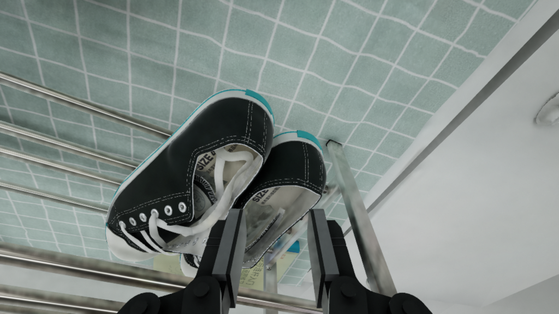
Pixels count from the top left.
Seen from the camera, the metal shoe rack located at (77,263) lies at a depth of 15.4 cm.
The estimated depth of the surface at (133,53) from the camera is 28.1 cm.
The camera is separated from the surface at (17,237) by 49.7 cm.
